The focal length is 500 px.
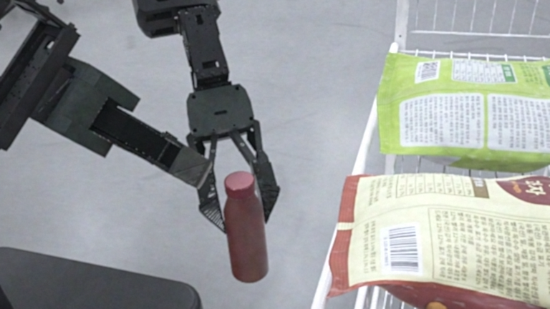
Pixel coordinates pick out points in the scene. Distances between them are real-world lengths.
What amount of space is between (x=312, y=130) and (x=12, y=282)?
1.336 metres

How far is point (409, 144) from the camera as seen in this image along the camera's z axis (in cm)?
47.2

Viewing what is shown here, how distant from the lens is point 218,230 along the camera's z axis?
169.0 centimetres

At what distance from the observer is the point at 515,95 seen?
45.9cm

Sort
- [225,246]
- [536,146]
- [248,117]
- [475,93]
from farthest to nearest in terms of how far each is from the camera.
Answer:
[225,246] > [248,117] > [475,93] > [536,146]

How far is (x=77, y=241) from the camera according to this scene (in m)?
1.703

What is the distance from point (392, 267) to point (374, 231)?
3.6 cm

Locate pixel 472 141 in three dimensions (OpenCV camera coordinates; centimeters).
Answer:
(17.8, -1.1, 44.9)

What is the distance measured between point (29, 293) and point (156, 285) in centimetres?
28.8

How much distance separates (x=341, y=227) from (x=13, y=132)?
24.8 centimetres

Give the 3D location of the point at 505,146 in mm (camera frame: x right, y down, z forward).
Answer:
(204, -7, 441)

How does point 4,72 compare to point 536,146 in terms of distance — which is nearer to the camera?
point 4,72

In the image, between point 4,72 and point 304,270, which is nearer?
point 4,72

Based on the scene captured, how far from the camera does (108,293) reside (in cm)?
109.9

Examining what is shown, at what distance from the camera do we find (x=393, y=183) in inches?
15.99

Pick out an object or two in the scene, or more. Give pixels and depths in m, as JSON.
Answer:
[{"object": "white wire rack", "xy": [401, 43], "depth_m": 0.725}, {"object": "green snack bag", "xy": [428, 113], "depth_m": 0.475}]

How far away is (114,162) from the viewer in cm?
208.2

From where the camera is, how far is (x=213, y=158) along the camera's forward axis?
60.2cm
